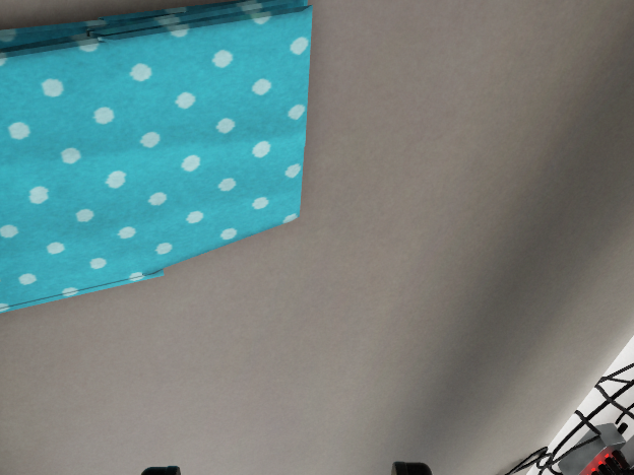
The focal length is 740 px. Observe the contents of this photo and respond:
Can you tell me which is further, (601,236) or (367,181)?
(601,236)

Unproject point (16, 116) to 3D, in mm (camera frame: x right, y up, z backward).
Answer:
(-126, 51, -308)

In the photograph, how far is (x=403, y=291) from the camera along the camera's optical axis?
53.2cm

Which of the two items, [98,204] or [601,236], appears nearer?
[98,204]

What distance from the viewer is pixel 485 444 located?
2.583 feet

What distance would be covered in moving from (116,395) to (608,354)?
48.4 cm

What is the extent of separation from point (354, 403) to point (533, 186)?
244 millimetres

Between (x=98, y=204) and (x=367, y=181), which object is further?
(x=367, y=181)

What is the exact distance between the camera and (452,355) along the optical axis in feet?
2.048

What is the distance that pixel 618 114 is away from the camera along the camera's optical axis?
476 millimetres

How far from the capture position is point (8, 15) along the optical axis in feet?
0.971

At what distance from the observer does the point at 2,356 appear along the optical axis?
433 mm

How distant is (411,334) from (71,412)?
0.259 metres

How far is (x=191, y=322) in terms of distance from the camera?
472mm

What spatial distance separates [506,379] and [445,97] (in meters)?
0.365

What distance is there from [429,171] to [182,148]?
0.545 ft

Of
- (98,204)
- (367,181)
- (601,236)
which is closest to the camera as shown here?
(98,204)

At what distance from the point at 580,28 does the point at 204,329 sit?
0.945 feet

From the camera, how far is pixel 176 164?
35.5cm

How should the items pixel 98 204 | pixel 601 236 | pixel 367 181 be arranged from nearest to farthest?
pixel 98 204 → pixel 367 181 → pixel 601 236

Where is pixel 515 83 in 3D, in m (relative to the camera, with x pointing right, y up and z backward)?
(0.112, 0.087, -0.424)

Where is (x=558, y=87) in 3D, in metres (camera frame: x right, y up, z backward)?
(0.141, 0.087, -0.439)

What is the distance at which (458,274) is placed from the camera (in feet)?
1.774
